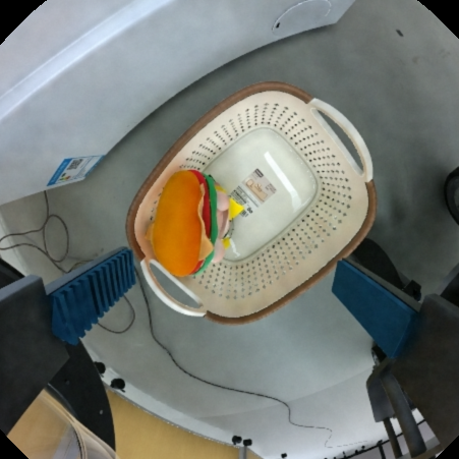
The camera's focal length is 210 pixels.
How far is the cream laundry basket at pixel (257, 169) from the end effector fingertips? ~28.7 cm
How far apart are the fingertips and the spot at pixel (179, 172)? ~19.8 cm
what correction lines the end effector up with the spot at pixel (190, 220)? horizontal and vertical left 4.8 cm, then up 0.4 cm
how much to move the arm left or right and up or down so it lines up with the spot at pixel (329, 51) right 18.1 cm, then up 32.6 cm
